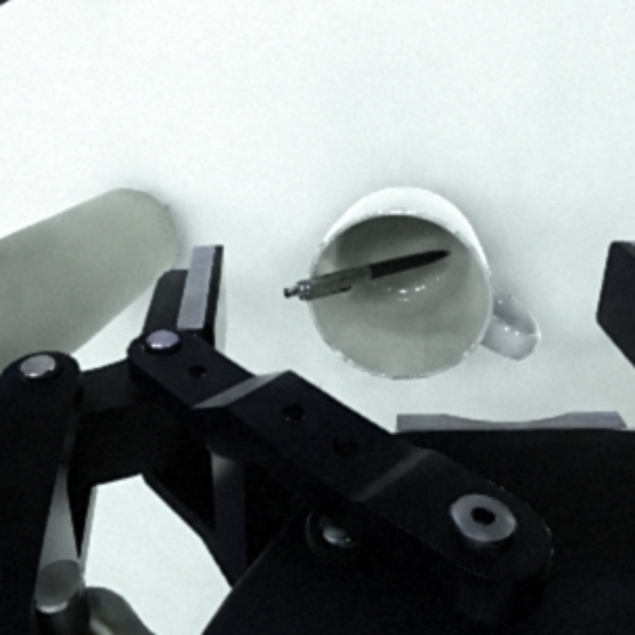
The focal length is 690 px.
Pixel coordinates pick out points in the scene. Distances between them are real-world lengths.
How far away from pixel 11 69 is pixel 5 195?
0.09 m

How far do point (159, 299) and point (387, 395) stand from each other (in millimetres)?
364

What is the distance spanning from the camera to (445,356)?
0.37 m

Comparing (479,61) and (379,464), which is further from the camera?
(479,61)

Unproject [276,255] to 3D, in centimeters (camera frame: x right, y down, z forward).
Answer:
(-2.8, -4.3, 45.8)

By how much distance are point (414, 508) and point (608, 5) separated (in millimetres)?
388

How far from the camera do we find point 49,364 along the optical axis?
104 millimetres

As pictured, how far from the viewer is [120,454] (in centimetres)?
10.8

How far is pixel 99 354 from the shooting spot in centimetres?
50.7

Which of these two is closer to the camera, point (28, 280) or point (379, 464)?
point (379, 464)

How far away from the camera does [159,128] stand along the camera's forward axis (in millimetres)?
438

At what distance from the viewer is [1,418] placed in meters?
0.10

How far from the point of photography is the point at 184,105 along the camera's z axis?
429mm

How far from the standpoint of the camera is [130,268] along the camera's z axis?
0.38 metres

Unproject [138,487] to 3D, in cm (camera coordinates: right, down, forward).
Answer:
(-13.9, 12.8, 54.5)

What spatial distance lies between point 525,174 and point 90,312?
262 mm
